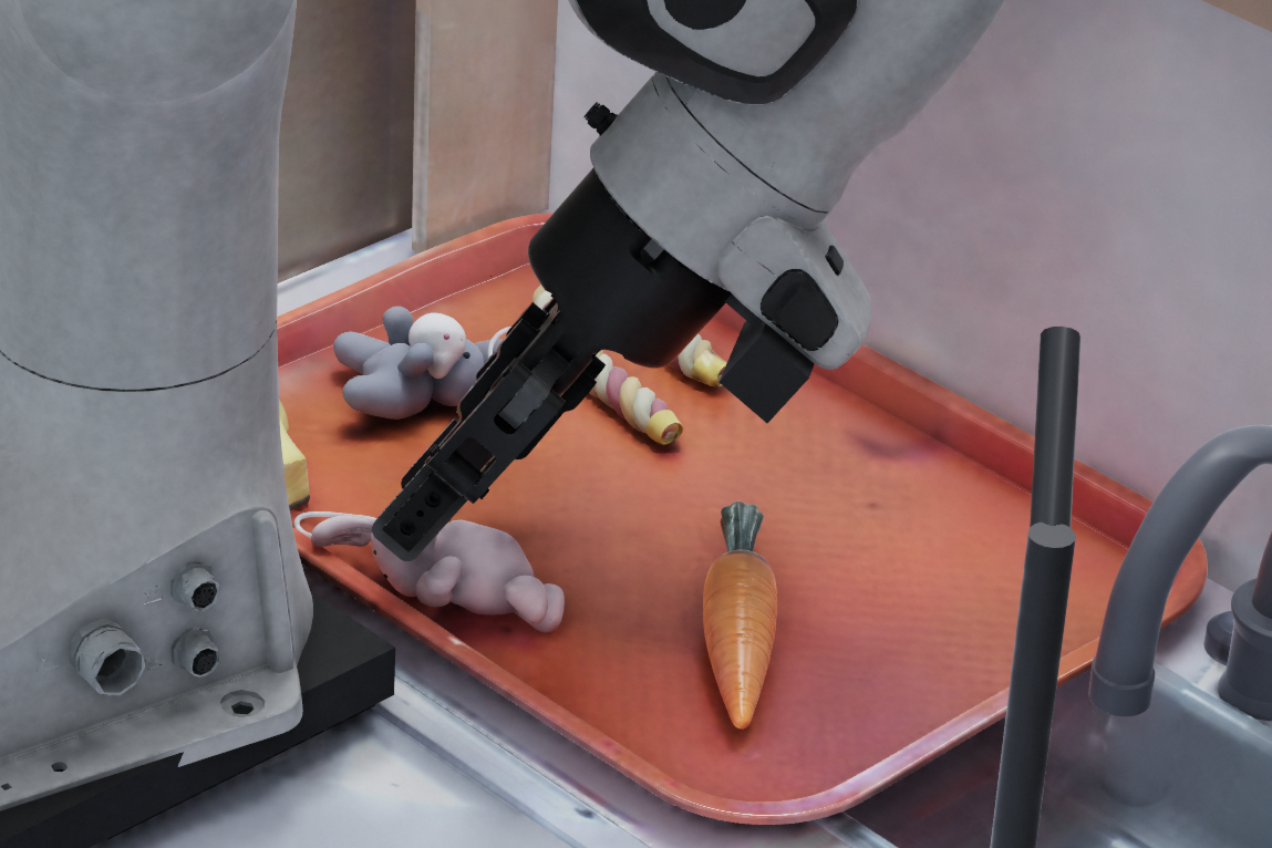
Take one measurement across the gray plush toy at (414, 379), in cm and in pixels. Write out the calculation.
True size ≈ 4.5 cm
Edge pixels: (408, 417), (425, 314)
Size in pixels = √((425 - 408)² + (417 - 314)²) = 104 px
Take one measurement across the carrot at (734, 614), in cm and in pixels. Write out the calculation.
True size ≈ 3.0 cm
Edge pixels: (702, 614), (777, 614)
Size in pixels = 777 - 702 = 75 px
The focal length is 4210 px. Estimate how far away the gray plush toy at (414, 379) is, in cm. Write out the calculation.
Distance = focal length · true size / size in pixels = 4210 · 4.5 / 104 = 182.2 cm
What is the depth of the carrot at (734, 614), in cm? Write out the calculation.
Distance = focal length · true size / size in pixels = 4210 · 3.0 / 75 = 168.4 cm
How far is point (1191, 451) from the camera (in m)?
1.753
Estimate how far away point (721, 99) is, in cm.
160.9
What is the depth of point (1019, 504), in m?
1.802
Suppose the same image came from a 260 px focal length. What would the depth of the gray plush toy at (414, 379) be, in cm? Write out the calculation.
Distance = focal length · true size / size in pixels = 260 · 4.5 / 104 = 11.2 cm
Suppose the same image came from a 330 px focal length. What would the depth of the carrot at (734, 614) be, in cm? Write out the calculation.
Distance = focal length · true size / size in pixels = 330 · 3.0 / 75 = 13.2 cm
